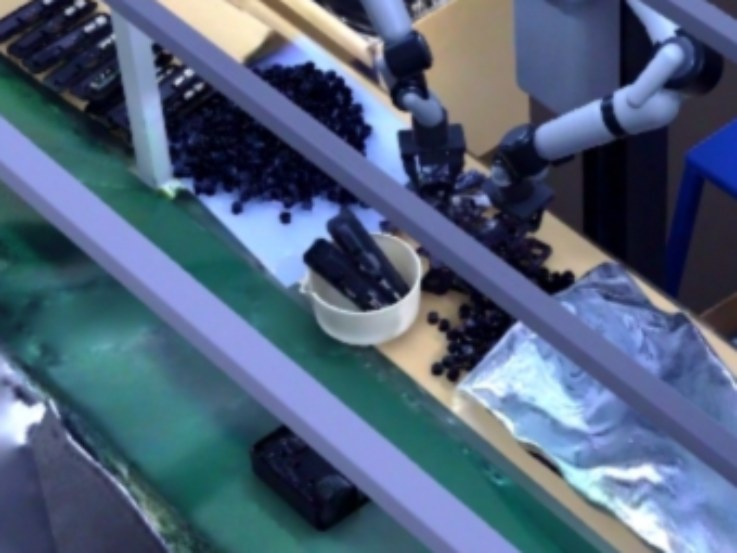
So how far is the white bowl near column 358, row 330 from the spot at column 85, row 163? Approximately 2.1 feet
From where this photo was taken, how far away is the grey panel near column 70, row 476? Approximately 13.5 feet
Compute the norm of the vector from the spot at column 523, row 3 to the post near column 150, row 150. Approximately 2.2 feet
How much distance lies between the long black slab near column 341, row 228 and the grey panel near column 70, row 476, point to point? Approximately 1.9 feet
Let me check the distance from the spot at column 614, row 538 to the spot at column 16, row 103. Approximately 4.6 feet
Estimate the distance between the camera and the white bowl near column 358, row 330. Approximately 13.9 feet
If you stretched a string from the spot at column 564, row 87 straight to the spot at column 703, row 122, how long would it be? Approximately 4.5 feet
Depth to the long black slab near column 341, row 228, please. Approximately 14.1 feet
